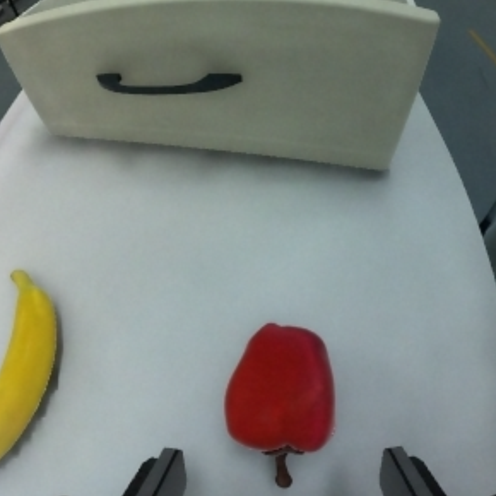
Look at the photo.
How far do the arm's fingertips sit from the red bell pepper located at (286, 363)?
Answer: Straight-line range from the fingertips to the red bell pepper: 5.6 centimeters.
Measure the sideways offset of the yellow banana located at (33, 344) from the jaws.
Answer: The left/right displacement of the yellow banana relative to the tool tip is 17.7 centimeters left.
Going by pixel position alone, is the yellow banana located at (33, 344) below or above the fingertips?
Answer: In the frame, the yellow banana located at (33, 344) is above the fingertips.
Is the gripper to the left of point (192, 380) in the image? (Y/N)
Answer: N
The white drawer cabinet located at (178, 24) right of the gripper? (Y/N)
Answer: N
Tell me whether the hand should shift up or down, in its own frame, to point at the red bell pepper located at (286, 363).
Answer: In the end effector's frame, pointing straight at the red bell pepper located at (286, 363) requires the gripper to move up.
